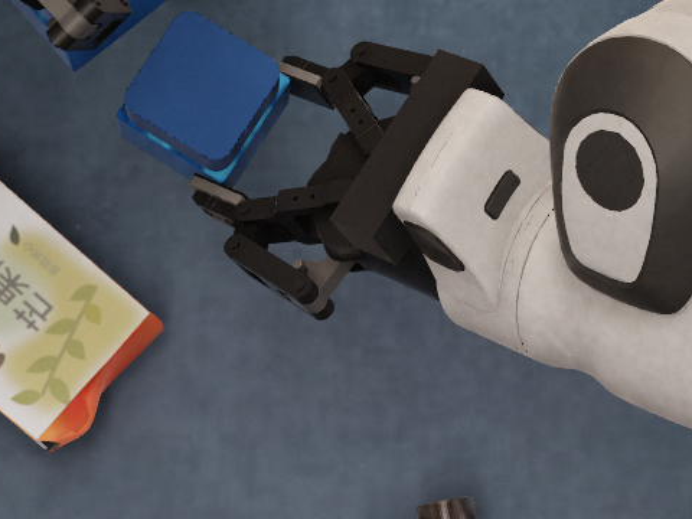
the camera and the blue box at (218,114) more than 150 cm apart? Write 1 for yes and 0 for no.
0
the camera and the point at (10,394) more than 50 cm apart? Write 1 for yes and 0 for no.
1
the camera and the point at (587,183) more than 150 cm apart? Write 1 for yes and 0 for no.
0
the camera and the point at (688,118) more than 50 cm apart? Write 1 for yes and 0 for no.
1
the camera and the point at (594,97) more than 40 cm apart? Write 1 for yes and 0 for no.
1
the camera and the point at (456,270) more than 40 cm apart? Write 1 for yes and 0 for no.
1
